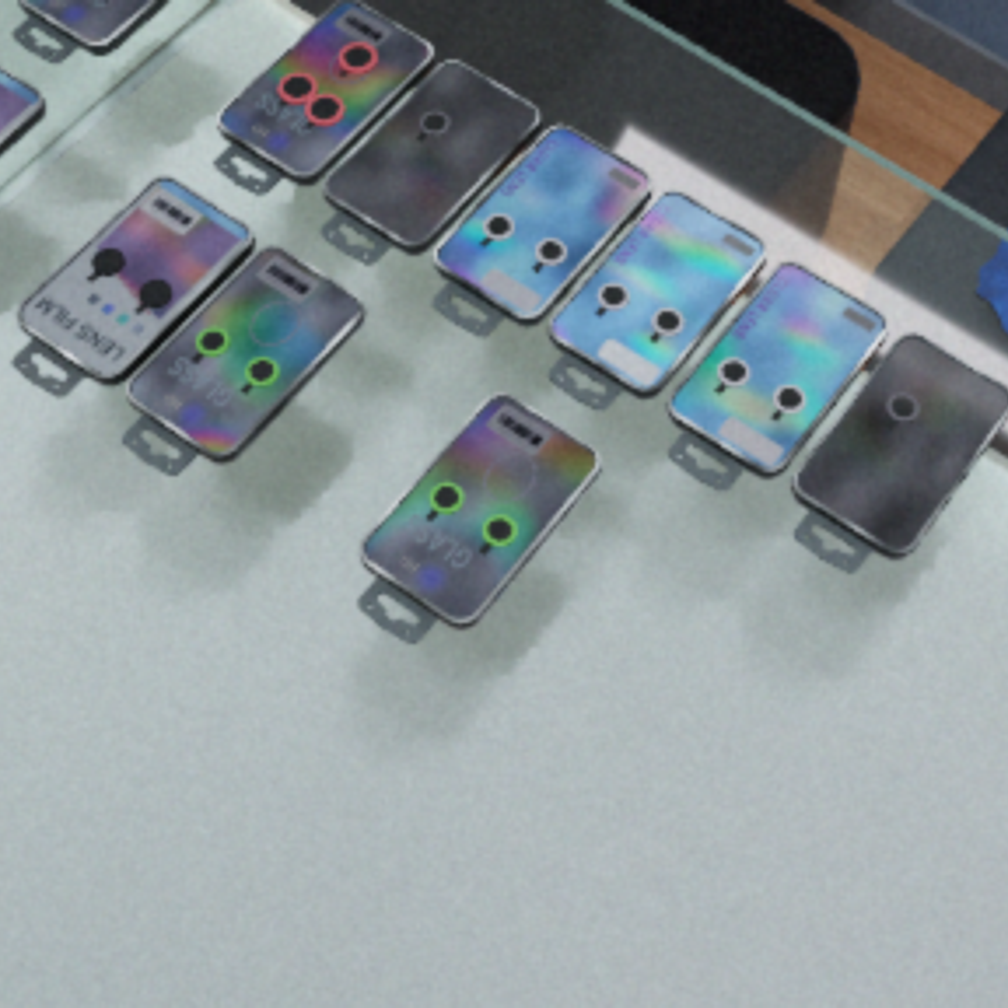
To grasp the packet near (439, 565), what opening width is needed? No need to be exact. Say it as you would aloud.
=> six centimetres
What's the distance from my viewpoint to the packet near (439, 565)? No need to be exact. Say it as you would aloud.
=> sixty-five centimetres
